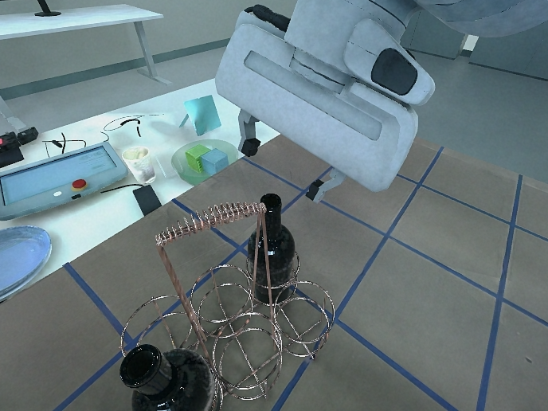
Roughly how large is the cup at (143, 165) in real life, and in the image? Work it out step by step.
Actual size ≈ 11.5 cm
Endpoints: (131, 147), (152, 180)
Apparent size = √((152 - 131)² + (180 - 147)²) = 39 px
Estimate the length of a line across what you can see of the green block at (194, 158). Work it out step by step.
Actual size ≈ 8.6 cm
Endpoints: (191, 168), (200, 144)
Apparent size = √((200 - 191)² + (168 - 144)²) = 26 px
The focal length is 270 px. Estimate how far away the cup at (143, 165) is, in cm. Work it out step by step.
Depth = focal length × actual size / apparent size = 270 × 11.5 / 39 = 79.6 cm
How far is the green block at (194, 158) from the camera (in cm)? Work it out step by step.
Depth = focal length × actual size / apparent size = 270 × 8.6 / 26 = 89.3 cm
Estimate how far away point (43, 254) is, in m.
0.633
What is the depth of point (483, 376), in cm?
42.9
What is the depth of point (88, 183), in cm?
77.2
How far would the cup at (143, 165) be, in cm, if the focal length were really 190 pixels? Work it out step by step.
Depth = focal length × actual size / apparent size = 190 × 11.5 / 39 = 56.0 cm
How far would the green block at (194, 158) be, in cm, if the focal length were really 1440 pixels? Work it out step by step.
Depth = focal length × actual size / apparent size = 1440 × 8.6 / 26 = 476.3 cm
